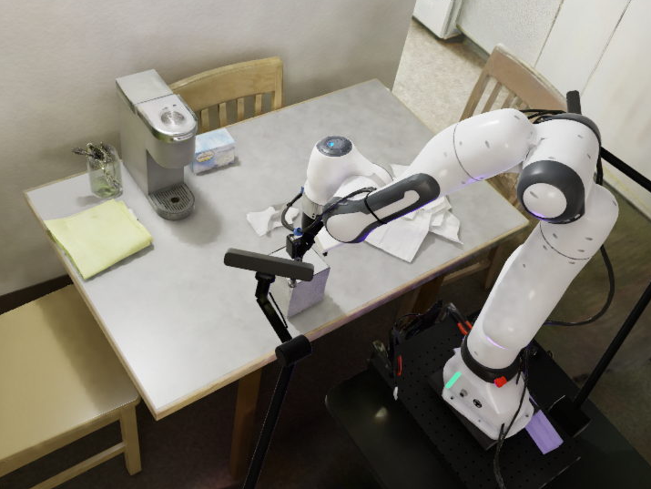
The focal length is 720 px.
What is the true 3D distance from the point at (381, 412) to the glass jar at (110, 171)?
About 0.92 m.

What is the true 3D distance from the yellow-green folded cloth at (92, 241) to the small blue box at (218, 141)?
About 0.46 m.

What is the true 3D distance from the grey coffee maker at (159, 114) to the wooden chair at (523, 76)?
About 1.30 m.

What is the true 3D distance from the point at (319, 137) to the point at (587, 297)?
About 1.45 m.

